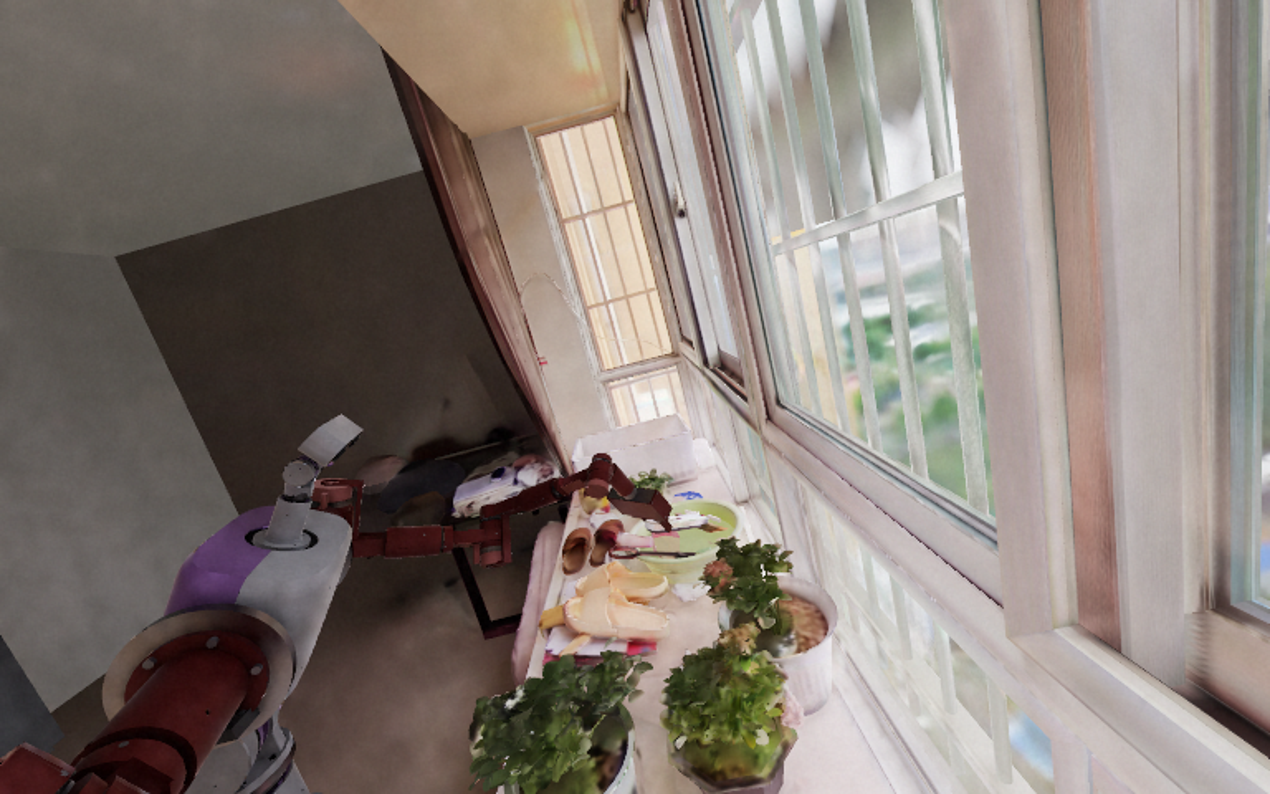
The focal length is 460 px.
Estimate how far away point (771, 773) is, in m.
0.682
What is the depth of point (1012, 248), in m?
0.241
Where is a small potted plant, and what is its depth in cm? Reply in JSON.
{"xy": [715, 707], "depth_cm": 69.7}
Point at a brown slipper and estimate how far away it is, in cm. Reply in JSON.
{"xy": [577, 556], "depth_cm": 162.2}
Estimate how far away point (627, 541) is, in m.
1.369
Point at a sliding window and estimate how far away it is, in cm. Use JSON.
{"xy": [668, 176], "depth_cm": 146.1}
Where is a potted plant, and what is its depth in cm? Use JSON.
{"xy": [534, 741], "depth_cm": 64.6}
